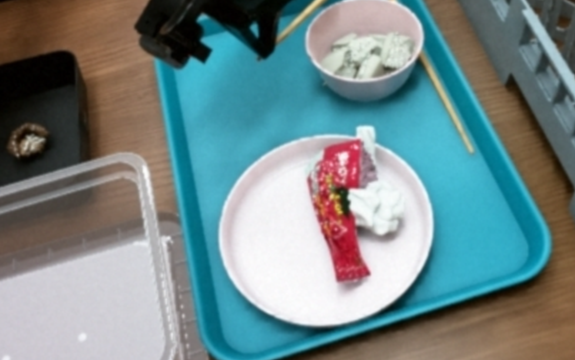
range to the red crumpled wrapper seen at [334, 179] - 546 mm
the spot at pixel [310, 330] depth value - 523 mm
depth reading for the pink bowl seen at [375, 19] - 669 mm
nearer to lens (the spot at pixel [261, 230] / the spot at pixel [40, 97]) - the spot at pixel [261, 230]
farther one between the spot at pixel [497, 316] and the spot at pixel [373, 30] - the spot at pixel [373, 30]
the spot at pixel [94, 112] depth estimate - 693 mm
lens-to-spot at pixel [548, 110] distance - 548 mm
